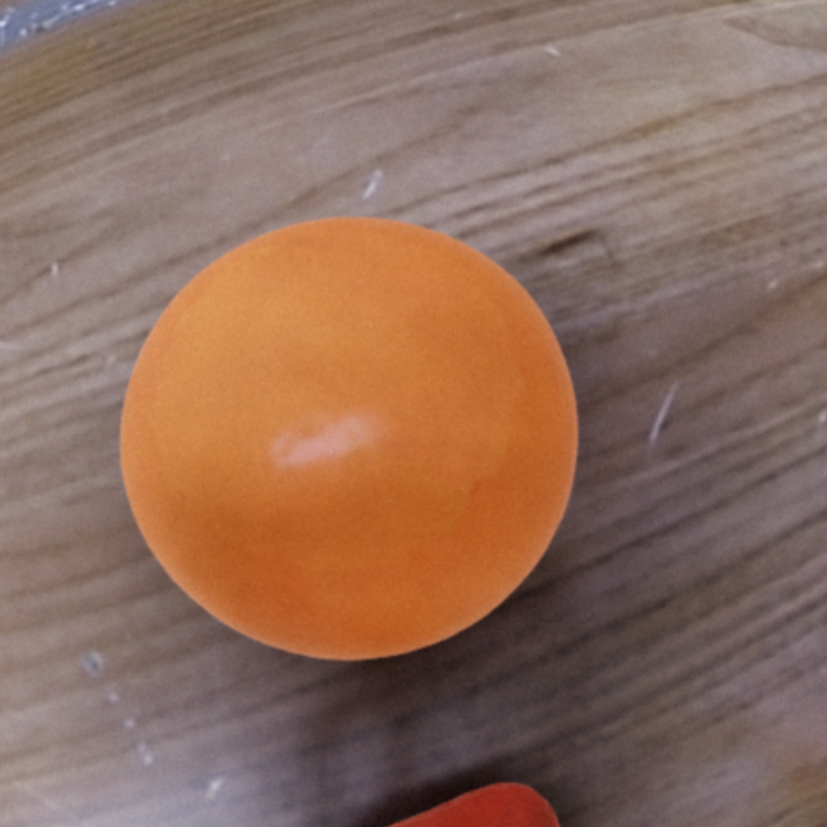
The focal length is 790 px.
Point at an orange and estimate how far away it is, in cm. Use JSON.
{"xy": [294, 443], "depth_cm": 9.6}
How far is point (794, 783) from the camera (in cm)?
14.3
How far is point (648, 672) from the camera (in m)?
0.153
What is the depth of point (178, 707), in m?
0.154
